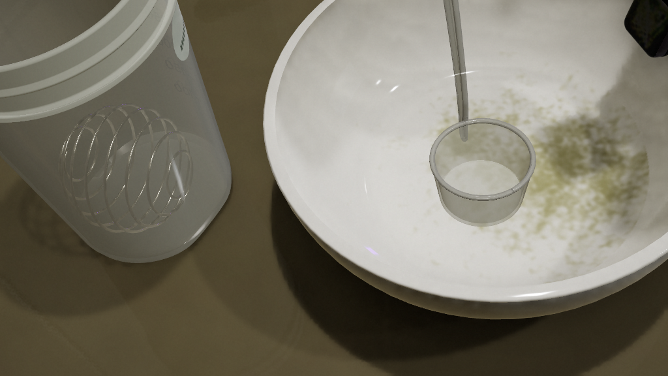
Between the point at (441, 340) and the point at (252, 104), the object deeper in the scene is the point at (252, 104).
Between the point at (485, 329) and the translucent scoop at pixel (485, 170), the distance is seven centimetres.
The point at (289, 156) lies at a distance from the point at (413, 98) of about eight centimetres.
